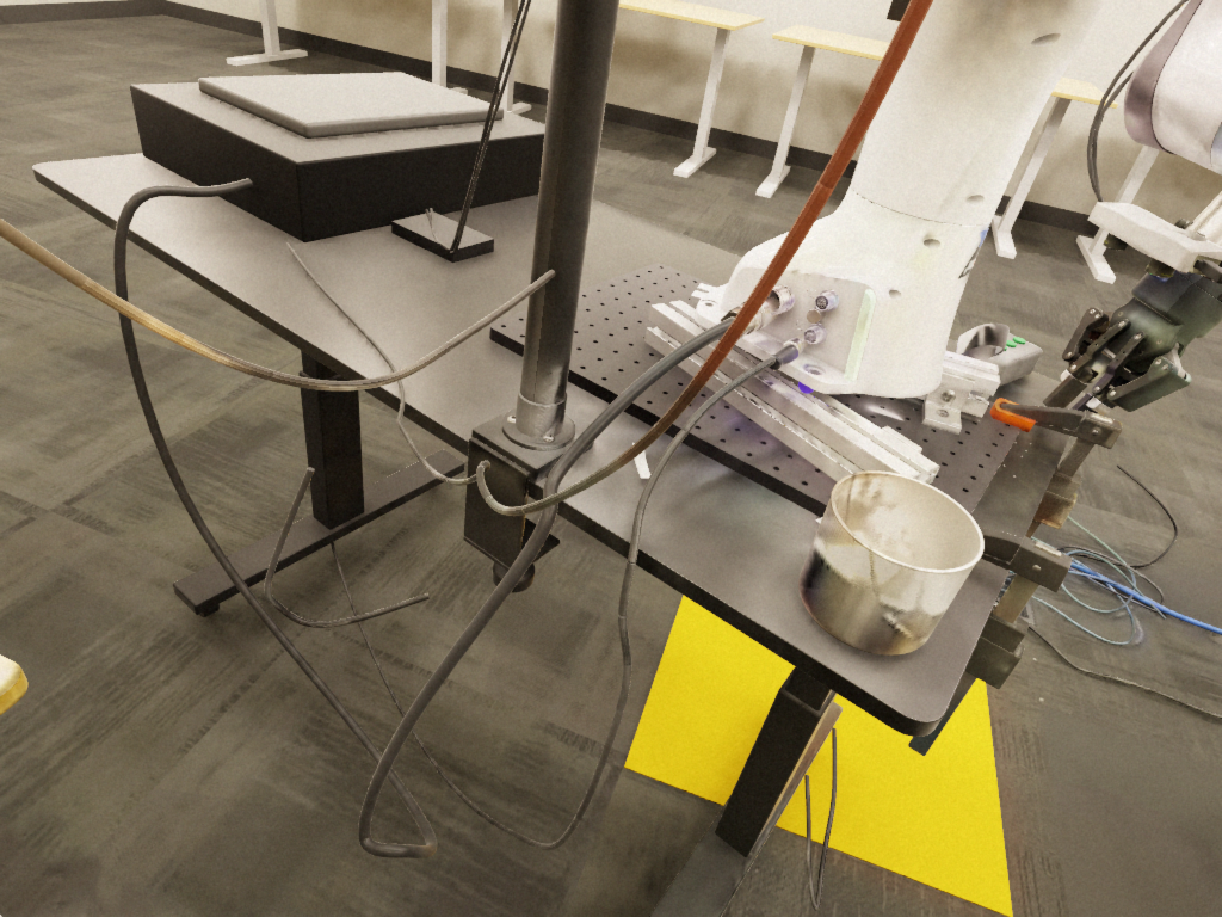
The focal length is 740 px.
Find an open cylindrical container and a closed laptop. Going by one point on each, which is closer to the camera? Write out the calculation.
Open cylindrical container: at (899, 551), depth ~ 51.7 cm
Closed laptop: at (304, 111), depth ~ 89.6 cm
Comparison: 51.7 < 89.6
Closer to the camera: open cylindrical container
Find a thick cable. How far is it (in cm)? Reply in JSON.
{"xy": [214, 354], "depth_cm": 29.5}
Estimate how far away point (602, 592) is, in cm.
149.0
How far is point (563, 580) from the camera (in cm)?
150.2
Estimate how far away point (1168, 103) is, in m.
0.61
